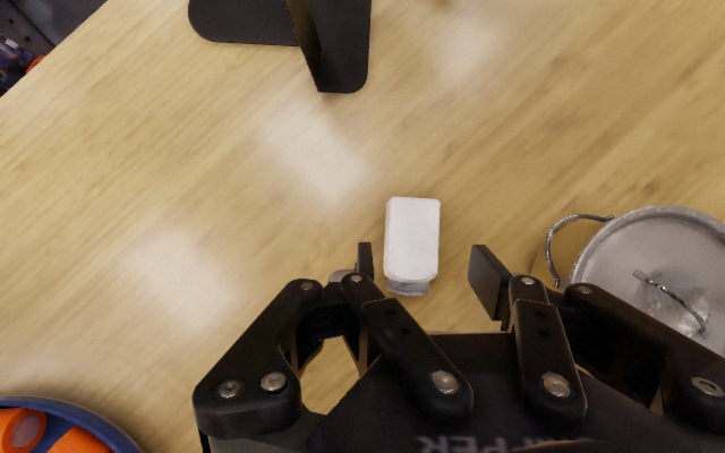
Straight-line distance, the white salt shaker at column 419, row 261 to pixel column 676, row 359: 141 mm.
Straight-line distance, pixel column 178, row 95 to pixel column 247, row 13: 85 mm.
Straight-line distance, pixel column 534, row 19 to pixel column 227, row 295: 327 mm.
